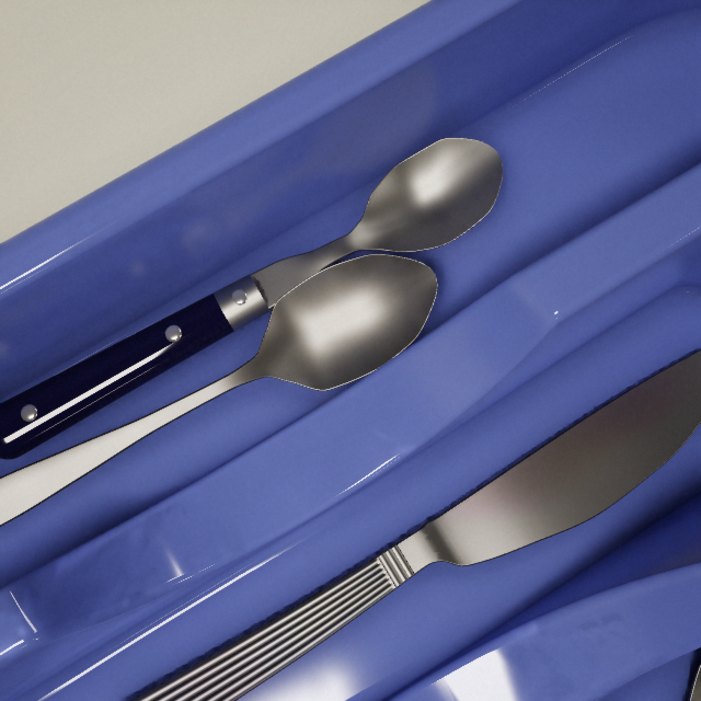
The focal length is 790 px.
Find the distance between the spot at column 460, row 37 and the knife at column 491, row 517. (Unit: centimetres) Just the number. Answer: 11.3
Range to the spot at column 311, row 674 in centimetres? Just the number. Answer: 18.9
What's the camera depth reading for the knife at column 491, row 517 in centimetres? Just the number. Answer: 19.1
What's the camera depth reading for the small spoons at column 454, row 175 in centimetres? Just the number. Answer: 21.0
